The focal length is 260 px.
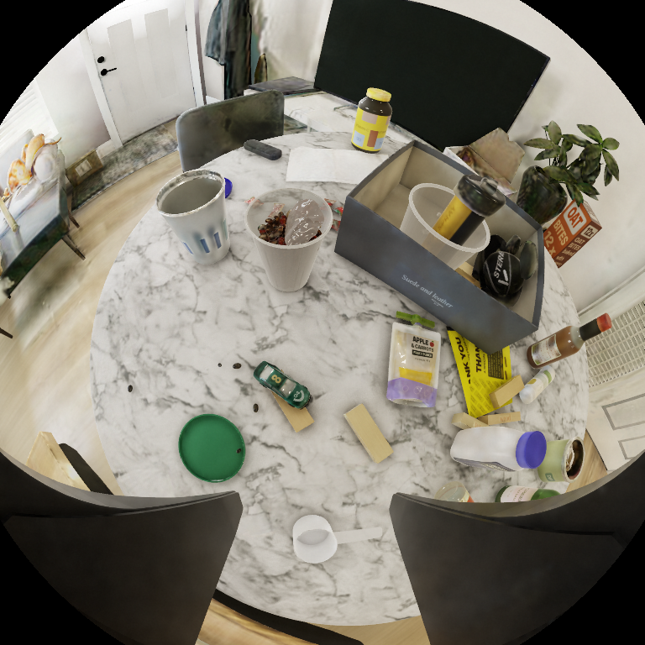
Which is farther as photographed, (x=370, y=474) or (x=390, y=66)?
(x=390, y=66)

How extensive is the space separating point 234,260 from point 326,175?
275 mm

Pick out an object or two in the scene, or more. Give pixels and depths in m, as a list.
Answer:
- dark grey remote (250, 147): 0.488 m
- fruit puree pouch (421, 350): 0.328 m
- brown sauce bottle (557, 343): 0.302 m
- dark green toy car (270, 375): 0.286 m

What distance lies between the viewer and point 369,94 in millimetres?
412

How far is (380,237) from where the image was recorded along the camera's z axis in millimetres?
314

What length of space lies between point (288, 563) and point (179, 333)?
339mm

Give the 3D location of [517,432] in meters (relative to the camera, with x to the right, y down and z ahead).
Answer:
(0.209, 0.118, 0.206)

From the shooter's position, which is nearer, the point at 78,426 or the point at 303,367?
the point at 303,367

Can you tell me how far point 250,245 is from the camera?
1.292 feet

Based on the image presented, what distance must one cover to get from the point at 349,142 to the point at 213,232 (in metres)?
0.48

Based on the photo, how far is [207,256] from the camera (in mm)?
349

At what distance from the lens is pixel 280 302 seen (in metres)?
0.36

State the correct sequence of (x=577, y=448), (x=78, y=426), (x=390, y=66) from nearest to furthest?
(x=577, y=448) → (x=390, y=66) → (x=78, y=426)

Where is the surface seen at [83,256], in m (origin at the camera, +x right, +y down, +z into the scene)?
(-1.536, -0.424, 1.137)

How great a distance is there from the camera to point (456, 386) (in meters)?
0.34

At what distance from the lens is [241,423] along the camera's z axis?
29.1 cm

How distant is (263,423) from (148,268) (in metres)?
0.31

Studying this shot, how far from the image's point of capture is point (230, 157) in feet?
1.61
